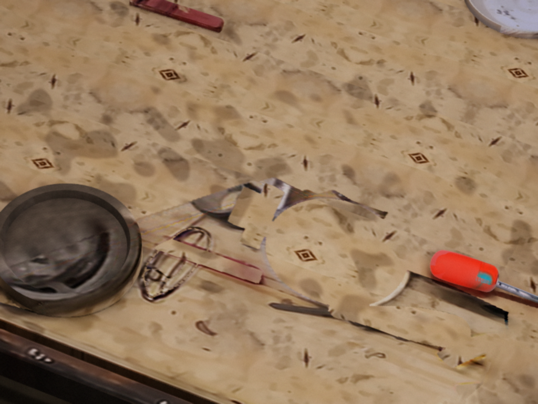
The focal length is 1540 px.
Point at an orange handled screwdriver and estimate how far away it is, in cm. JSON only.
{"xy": [459, 269], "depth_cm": 120.0}
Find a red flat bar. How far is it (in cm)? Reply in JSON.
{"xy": [182, 16], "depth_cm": 138.9}
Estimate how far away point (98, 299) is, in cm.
115.3
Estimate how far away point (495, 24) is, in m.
1.42
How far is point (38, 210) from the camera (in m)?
1.21
